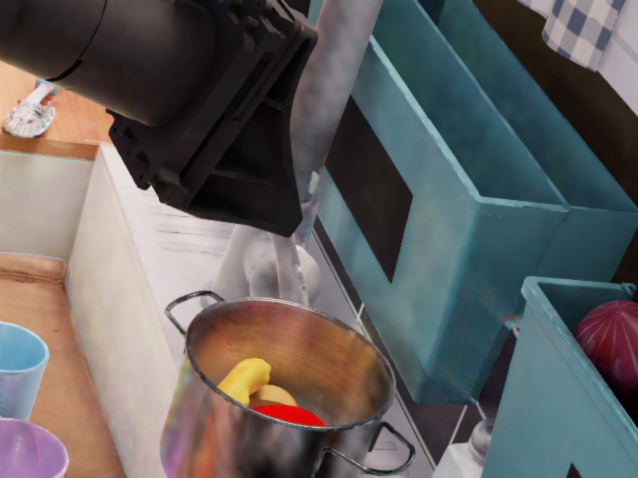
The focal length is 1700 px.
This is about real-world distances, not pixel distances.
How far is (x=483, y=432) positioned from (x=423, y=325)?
0.064 meters

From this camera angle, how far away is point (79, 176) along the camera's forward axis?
1.001 metres

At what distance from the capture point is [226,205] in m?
0.775

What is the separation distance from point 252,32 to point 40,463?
24.7 cm

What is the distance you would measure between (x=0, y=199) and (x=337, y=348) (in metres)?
0.303

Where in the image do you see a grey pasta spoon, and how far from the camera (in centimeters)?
[20,125], 98.2 centimeters

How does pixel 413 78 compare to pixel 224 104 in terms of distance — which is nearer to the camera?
pixel 224 104

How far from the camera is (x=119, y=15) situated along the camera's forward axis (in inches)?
27.00

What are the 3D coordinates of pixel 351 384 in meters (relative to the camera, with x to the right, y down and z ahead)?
(0.015, 0.067, 0.774)

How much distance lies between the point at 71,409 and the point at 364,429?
0.261 m

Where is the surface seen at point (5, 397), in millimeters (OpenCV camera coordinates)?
(-153, 78, 828)

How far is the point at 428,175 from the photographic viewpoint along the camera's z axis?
2.464 ft

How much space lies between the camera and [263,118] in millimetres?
754

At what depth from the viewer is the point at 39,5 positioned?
66.4 centimetres

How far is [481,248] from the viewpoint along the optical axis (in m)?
0.719

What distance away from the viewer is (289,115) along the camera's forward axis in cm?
74.5

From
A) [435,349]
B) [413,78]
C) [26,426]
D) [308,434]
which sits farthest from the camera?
[413,78]

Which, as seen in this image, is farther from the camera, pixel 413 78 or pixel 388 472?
pixel 413 78
